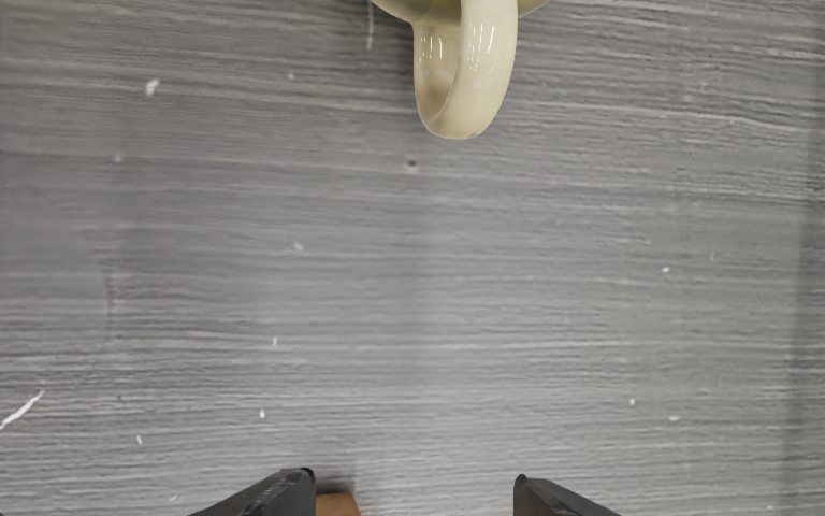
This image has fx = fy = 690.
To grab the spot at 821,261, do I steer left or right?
right
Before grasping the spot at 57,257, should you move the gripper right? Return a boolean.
False
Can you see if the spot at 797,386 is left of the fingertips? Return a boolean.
False
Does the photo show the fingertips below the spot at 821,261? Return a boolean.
True
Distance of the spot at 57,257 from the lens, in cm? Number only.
23.7
